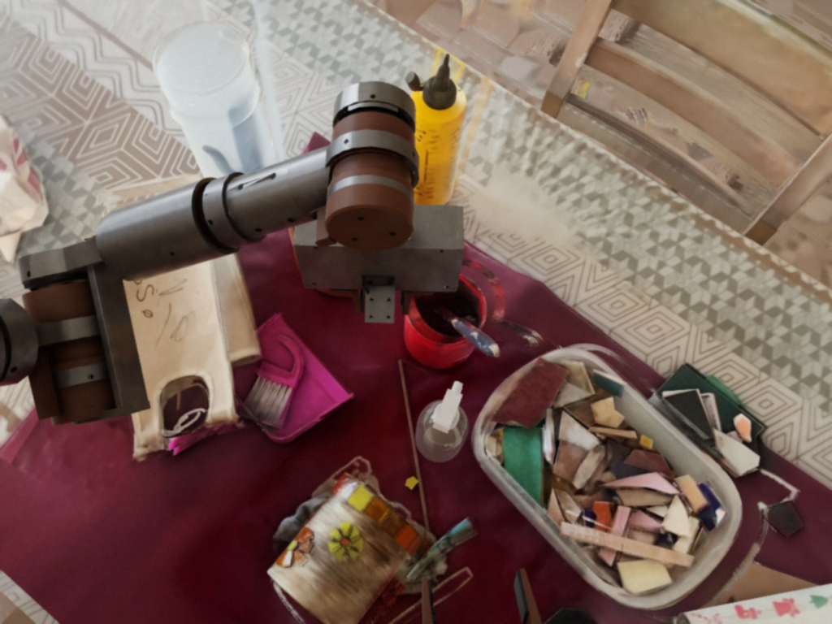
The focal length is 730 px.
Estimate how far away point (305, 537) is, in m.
0.736
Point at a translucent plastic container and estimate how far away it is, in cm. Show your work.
Pixel: (218, 130)
Edges: (169, 114), (262, 83)
Apparent size = √((262 - 169)² + (114 - 83)²) = 98 px
Physical size ≈ 10.2 cm
Depth = focal length · physical size / apparent size = 730 · 10.2 / 98 = 76.0 cm
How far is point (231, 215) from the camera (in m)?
0.505
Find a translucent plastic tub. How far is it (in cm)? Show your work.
Pixel: (654, 421)
Edges: (501, 382), (708, 575)
Apparent size = √((708 - 501)² + (575 - 382)²) = 283 px
Physical size ≈ 29.6 cm
Depth = focal length · physical size / apparent size = 730 · 29.6 / 283 = 76.4 cm
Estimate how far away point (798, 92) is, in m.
0.978
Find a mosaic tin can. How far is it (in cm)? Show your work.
Pixel: (370, 548)
Edges: (302, 608), (387, 503)
Apparent size = √((387 - 302)² + (608 - 503)²) = 135 px
Physical size ≈ 12.7 cm
Depth = focal length · physical size / apparent size = 730 · 12.7 / 135 = 68.7 cm
